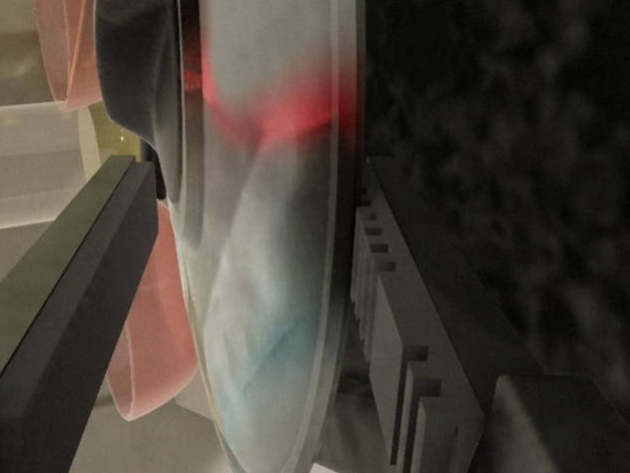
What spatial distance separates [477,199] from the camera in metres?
0.142

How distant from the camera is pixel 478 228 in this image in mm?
144

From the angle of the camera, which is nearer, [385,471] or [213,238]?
[213,238]

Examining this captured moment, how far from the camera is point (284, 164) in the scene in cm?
8.8

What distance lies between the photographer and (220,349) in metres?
0.145

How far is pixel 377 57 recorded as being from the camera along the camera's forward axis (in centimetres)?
16.4

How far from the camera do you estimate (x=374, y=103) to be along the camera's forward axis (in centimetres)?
16.9

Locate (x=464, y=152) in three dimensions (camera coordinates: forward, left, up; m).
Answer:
(0.143, -0.032, 0.018)

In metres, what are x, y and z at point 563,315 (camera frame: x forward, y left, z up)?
(0.128, -0.047, -0.015)

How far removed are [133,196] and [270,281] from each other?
0.031m

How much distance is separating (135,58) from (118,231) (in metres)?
0.097

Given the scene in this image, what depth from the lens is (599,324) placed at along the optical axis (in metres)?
0.121

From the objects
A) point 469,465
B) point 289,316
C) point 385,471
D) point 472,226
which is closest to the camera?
point 469,465

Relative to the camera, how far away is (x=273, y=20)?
0.084 metres

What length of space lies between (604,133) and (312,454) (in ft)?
0.236

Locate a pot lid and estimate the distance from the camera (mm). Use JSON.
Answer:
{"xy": [209, 71], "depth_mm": 116}

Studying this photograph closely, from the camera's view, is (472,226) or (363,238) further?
(472,226)

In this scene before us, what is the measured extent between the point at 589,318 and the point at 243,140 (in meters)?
0.071
